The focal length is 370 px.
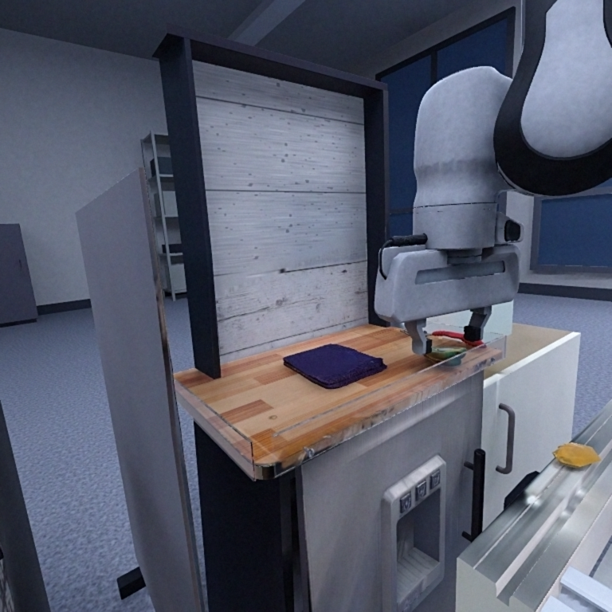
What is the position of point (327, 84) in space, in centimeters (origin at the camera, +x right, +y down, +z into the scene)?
(3.2, -32.5, 54.4)

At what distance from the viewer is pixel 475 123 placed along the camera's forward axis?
1.187 ft

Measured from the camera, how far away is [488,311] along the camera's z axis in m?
0.461

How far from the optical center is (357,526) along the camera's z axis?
392mm

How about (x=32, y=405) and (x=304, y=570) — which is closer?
(x=304, y=570)

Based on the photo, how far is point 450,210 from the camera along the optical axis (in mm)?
382

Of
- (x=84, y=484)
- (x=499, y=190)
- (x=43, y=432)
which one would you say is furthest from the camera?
(x=43, y=432)

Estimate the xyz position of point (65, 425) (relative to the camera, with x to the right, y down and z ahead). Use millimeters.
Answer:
(-932, 465, 1433)

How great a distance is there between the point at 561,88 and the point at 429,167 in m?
0.139

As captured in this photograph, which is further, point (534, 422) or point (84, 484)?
point (84, 484)

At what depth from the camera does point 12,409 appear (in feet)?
5.285

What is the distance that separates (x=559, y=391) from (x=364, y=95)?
0.698 m

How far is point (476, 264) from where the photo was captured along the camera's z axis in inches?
16.96

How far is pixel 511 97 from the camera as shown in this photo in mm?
286

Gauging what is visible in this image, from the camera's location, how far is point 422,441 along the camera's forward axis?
44.8cm

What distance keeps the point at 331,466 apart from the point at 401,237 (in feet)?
0.791

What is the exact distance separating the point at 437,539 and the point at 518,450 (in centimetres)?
29.3
